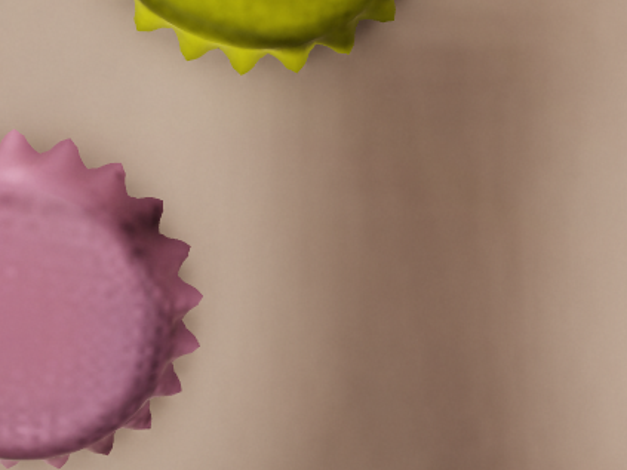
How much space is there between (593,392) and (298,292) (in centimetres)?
3.0

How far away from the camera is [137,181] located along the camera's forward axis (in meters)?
0.094

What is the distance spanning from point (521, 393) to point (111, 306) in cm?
3.8

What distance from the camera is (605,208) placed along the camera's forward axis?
0.094 metres

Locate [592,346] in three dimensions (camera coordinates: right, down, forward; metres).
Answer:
(0.026, 0.010, 0.097)

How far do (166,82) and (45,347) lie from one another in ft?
0.082

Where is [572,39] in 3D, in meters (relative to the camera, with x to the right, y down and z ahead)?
(0.023, -0.017, 0.090)

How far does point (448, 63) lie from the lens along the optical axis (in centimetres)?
9.1

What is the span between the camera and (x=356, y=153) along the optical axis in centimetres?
9.3

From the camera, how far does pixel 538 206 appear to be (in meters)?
0.094

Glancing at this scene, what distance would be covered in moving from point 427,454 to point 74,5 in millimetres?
52

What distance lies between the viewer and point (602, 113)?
0.092m

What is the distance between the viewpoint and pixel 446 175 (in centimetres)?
9.3

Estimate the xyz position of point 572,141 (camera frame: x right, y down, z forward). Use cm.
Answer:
(2.3, -0.8, 9.3)

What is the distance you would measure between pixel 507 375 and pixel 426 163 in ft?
0.071

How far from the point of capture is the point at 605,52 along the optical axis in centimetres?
9.1

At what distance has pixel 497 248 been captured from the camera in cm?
9.5

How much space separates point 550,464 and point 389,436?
1.6cm
